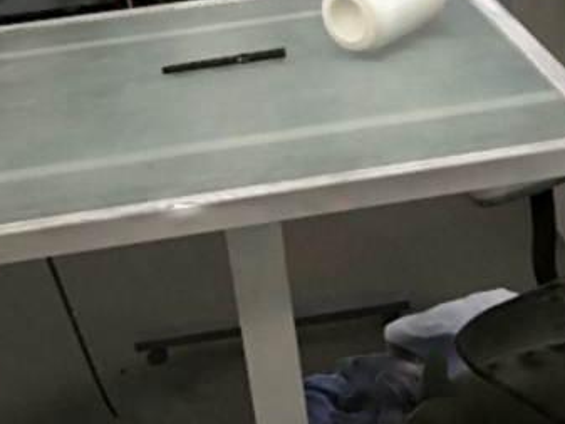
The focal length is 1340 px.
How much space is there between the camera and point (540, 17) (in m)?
3.29

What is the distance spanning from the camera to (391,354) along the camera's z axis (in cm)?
283.4

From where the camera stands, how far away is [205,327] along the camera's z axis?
3051 mm

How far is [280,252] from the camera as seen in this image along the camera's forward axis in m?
1.49

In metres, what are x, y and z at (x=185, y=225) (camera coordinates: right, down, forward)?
(-0.081, 0.012, 1.134)

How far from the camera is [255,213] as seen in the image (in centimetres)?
113.6

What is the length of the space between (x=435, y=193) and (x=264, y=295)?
0.40 meters

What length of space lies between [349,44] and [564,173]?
0.36m

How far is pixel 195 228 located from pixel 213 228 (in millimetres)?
15

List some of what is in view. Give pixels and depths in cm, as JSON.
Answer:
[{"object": "white mug", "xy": [384, 0], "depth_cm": 140.9}]

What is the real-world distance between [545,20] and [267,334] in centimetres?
194.6

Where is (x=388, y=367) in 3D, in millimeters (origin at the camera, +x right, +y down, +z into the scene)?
(222, 328, 2793)

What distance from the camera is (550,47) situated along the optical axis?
3239 mm

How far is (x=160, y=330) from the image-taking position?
3066 millimetres

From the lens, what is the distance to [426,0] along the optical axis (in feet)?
4.78
